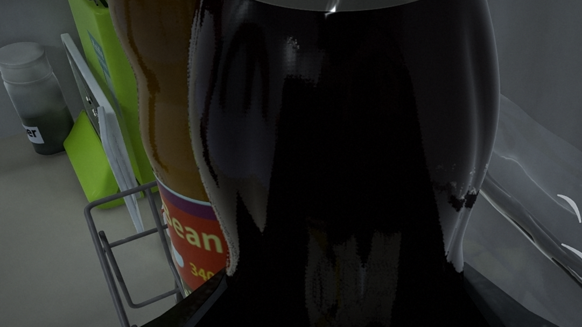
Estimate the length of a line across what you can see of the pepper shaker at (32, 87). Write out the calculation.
Real span ≈ 13.0 cm
Opposite edges: (14, 43), (59, 152)
Apparent span = √((59 - 14)² + (152 - 43)²) = 118 px
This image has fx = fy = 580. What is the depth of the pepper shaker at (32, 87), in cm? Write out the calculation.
Depth = focal length · real span / apparent span = 580 · 13.0 / 118 = 63.9 cm
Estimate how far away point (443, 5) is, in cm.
7.2
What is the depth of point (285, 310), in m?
0.103
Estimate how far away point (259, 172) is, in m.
0.079
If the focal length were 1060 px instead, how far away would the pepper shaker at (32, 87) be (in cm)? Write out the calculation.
Depth = focal length · real span / apparent span = 1060 · 13.0 / 118 = 116.8 cm
